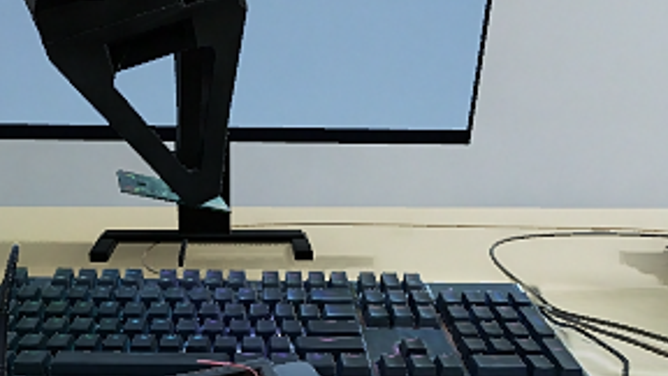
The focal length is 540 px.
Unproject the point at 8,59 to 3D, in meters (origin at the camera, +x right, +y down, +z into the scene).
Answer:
(-0.299, -0.115, 0.471)

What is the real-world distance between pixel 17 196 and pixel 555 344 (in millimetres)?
1236

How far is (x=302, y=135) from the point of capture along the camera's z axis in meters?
0.54

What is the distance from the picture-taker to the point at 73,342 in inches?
13.72

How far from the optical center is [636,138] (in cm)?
147.6

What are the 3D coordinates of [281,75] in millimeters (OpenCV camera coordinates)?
(-55, -103, 523)

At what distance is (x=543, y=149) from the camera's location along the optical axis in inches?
56.59

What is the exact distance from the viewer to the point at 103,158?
1233 mm

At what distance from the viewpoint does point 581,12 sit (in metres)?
1.36

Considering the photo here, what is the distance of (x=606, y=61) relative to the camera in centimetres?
140.6

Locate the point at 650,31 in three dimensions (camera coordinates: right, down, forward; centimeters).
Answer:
(72.2, -35.3, 140.7)

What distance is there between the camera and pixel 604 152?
1.47 meters

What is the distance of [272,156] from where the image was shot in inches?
51.56
